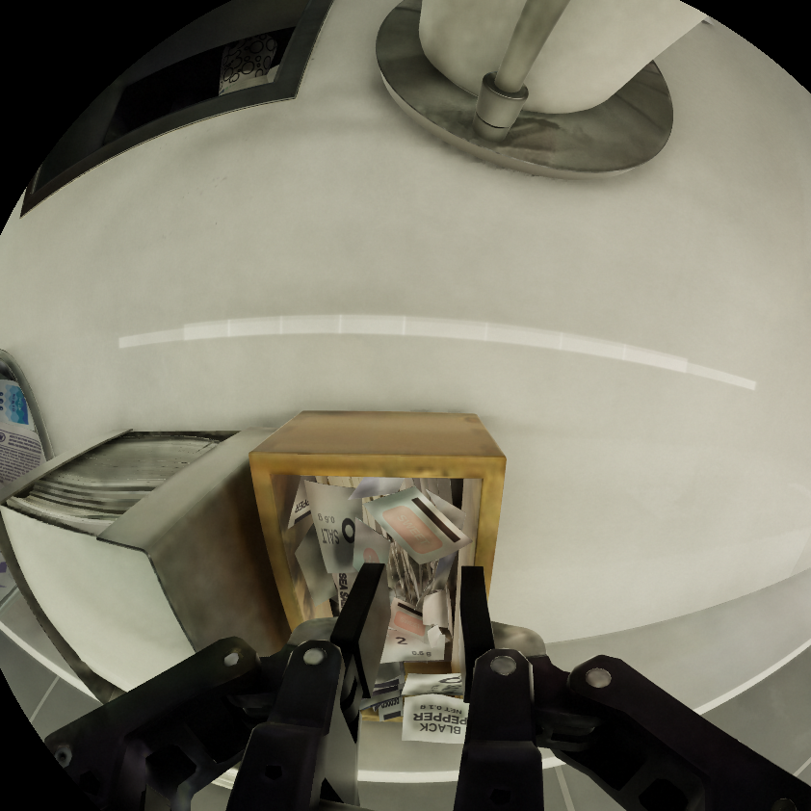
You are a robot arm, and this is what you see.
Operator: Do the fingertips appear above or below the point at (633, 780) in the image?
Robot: The fingertips appear above the point at (633, 780) in the image.
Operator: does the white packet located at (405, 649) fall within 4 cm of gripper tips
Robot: No.
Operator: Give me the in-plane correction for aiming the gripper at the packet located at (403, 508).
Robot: Shift 0.8 cm to the left and 2.3 cm up.
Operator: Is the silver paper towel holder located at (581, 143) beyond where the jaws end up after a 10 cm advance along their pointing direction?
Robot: No.
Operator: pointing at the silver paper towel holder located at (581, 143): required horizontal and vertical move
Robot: Move 7.0 cm to the right and 18.6 cm up to align with the silver paper towel holder located at (581, 143).
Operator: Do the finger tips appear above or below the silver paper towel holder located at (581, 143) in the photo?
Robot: In the photo, the finger tips are below the silver paper towel holder located at (581, 143).
